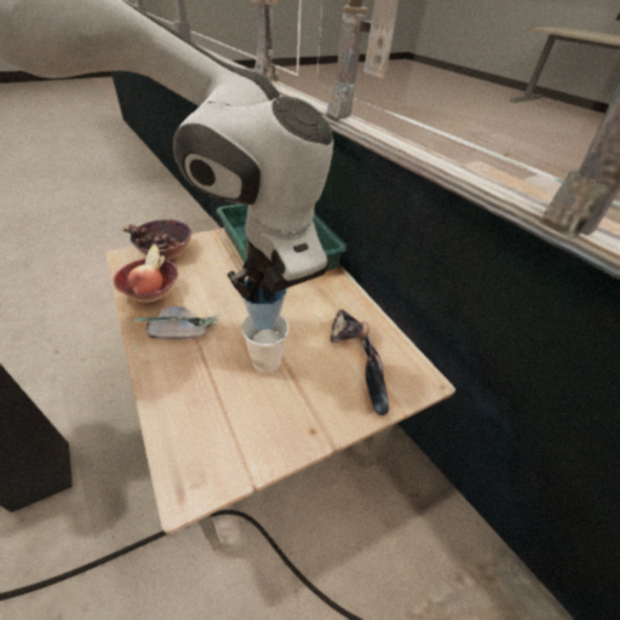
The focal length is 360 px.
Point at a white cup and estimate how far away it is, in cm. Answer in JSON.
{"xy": [270, 359], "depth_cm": 70.9}
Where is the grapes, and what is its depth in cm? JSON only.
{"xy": [156, 240], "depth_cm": 100.2}
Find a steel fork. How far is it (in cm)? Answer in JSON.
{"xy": [197, 321], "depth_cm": 82.8}
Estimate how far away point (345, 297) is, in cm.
94.6
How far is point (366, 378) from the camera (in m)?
0.737
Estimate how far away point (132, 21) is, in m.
0.405
